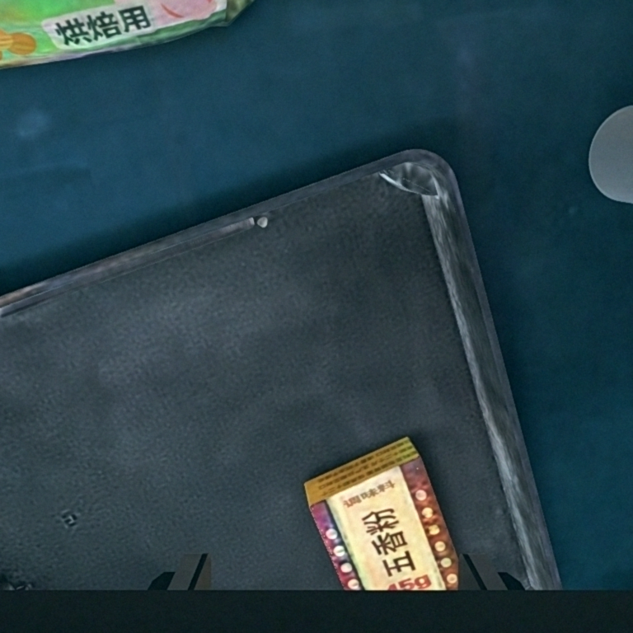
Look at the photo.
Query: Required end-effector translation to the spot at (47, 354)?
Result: 124 millimetres left, 52 millimetres up and 99 millimetres forward
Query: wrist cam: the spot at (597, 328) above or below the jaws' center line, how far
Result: 59 millimetres up
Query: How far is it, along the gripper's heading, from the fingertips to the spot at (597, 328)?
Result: 141 millimetres
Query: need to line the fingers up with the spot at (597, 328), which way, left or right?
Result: right
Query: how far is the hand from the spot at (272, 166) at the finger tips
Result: 171 millimetres
